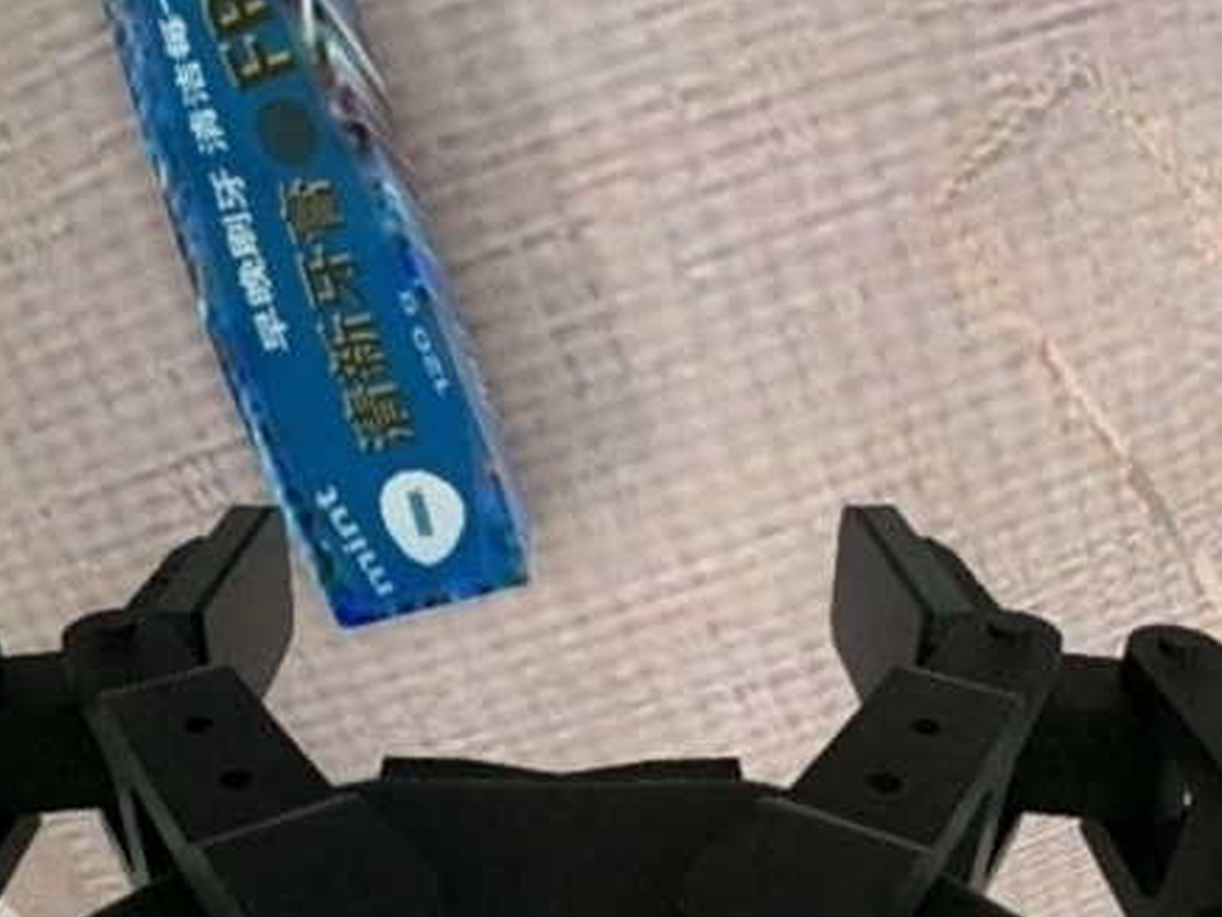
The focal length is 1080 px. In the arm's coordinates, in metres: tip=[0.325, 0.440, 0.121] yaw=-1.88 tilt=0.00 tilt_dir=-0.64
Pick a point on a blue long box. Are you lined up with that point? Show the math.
Blue long box: pixel (301, 107)
Spot straight below the gripper: (561, 359)
Offset right in the picture ≈ -0.056 m
Offset up in the picture ≈ 0.066 m
Picture right, in the arm's axes = (cos(yaw), sin(yaw)) = (cos(-1.88), sin(-1.88)) = (-0.304, -0.953)
Picture up, in the arm's axes = (-sin(yaw), cos(yaw)) = (0.953, -0.304)
Move = offset right × picture right + offset up × picture up = -0.056 × (-0.304, -0.953) + 0.066 × (0.953, -0.304) = (0.080, 0.033) m
Target = tip + move = (0.325, 0.440) + (0.080, 0.033) = (0.405, 0.473) m
Length of the move = √(0.080² + 0.033²) = 0.087 m
Lined up (within 0.02 m)? 0.087 ≥ 0.02, so no
